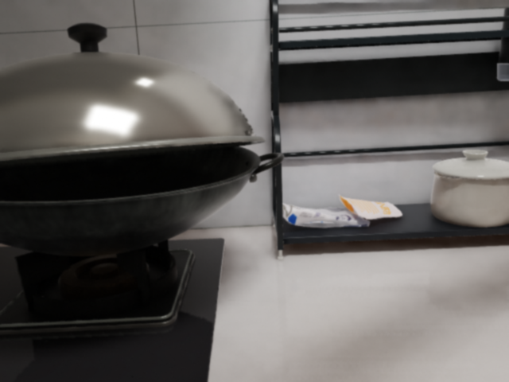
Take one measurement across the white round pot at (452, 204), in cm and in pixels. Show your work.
Physical size ≈ 7.8 cm
Opposite edges: (468, 225), (472, 179)
Apparent size = √((472 - 468)² + (225 - 179)²) = 46 px
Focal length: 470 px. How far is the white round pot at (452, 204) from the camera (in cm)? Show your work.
Depth = focal length · physical size / apparent size = 470 · 7.8 / 46 = 79.7 cm
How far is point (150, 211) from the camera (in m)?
0.458
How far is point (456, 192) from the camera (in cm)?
76.4
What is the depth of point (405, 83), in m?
0.850
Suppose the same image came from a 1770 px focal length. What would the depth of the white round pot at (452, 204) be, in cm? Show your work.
Depth = focal length · physical size / apparent size = 1770 · 7.8 / 46 = 300.1 cm
